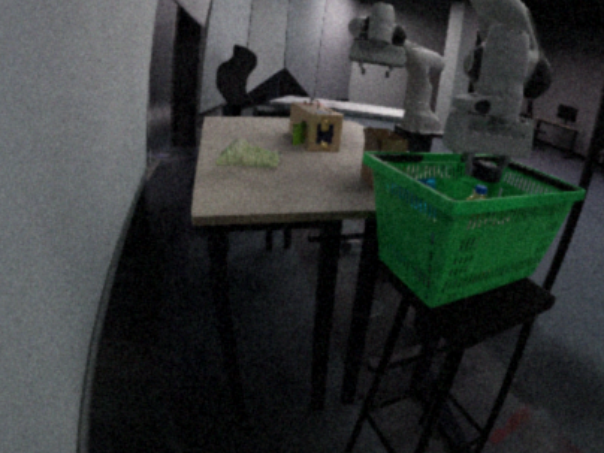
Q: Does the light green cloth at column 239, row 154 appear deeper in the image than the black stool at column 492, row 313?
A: Yes
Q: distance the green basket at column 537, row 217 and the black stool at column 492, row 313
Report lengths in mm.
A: Approx. 196 mm
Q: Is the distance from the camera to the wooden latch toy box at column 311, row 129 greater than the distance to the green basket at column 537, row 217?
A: Yes
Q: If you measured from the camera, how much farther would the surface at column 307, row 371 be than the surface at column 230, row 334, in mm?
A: Approx. 408 mm
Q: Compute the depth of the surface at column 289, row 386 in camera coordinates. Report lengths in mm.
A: Approx. 1192 mm
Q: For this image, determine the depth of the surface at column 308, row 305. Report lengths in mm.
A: Approx. 1626 mm
